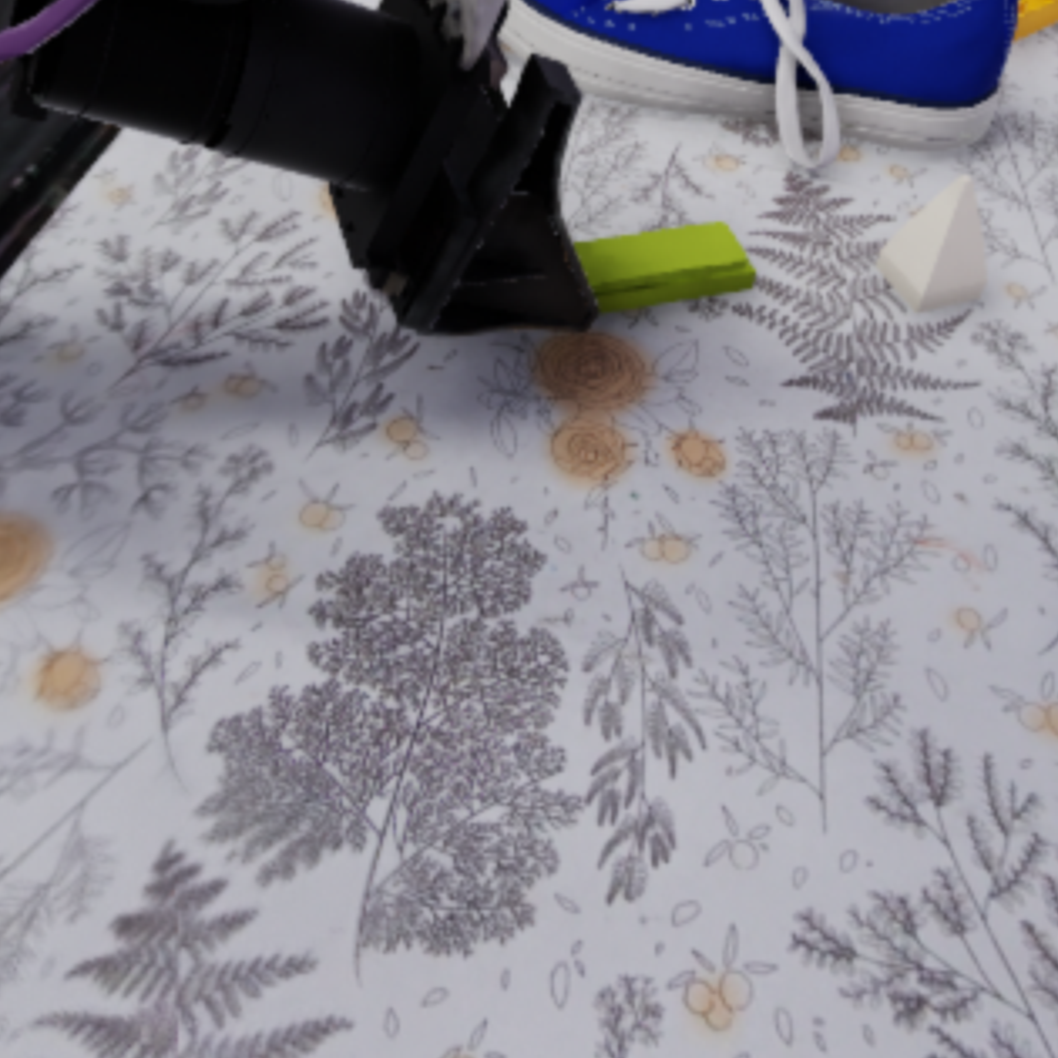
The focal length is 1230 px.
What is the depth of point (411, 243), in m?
0.42
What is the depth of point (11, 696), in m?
0.36
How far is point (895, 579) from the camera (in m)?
0.41
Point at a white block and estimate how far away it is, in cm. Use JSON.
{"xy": [928, 253], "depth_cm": 49.2}
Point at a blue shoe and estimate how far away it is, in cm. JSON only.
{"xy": [623, 5], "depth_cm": 58.8}
